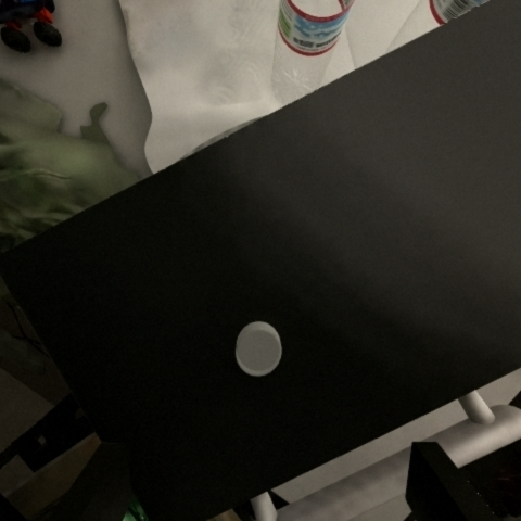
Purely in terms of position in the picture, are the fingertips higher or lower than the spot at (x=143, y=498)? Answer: In the picture, the fingertips appear higher than the spot at (x=143, y=498).
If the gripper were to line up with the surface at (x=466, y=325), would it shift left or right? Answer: The answer is right.
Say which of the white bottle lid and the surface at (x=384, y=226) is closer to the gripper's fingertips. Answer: The white bottle lid is nearer.
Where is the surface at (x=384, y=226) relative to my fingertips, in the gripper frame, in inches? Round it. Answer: Go 3 inches right, 3 inches up and 3 inches forward.
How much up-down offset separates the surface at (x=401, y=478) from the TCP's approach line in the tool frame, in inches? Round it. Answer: Move 3 inches down.
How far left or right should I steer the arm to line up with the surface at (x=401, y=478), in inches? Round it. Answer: 3 inches right.
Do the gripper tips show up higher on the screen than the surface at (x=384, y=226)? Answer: No.
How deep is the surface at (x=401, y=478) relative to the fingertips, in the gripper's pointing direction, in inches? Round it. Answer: 2 inches from the fingertips.
